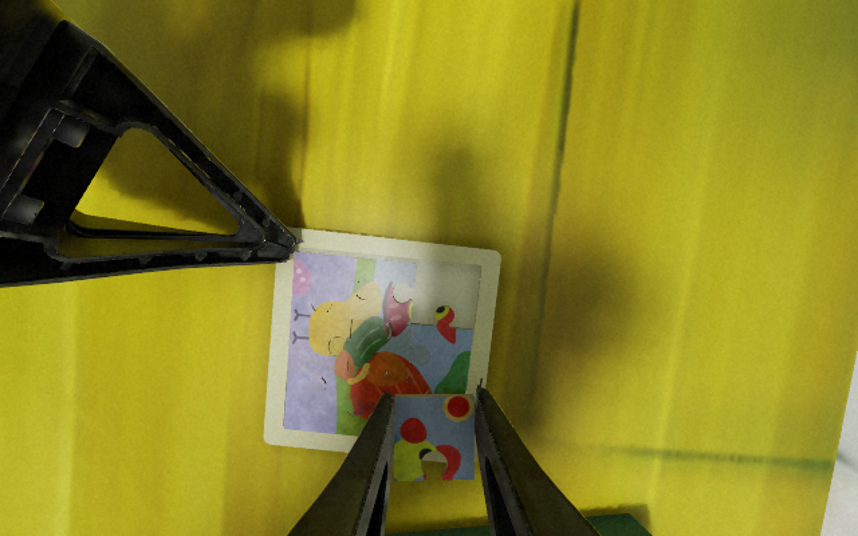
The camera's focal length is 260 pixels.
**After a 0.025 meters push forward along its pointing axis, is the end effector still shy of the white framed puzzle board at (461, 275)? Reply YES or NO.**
YES

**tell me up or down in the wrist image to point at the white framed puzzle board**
Up

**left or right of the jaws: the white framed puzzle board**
Right

